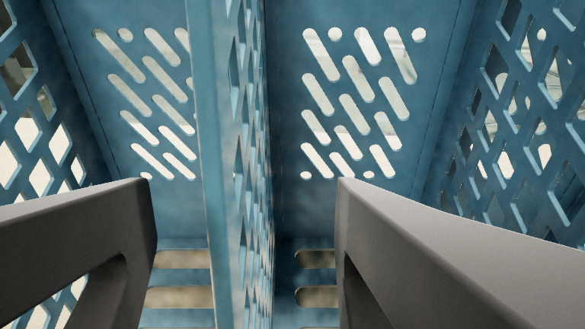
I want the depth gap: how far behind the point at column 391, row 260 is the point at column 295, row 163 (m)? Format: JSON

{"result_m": 0.184}

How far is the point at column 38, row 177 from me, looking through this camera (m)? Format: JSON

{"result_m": 0.309}

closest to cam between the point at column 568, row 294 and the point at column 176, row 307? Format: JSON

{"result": "point at column 568, row 294"}

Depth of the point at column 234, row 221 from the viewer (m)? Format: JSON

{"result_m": 0.086}

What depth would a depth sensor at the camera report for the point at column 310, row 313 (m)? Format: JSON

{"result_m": 0.234}

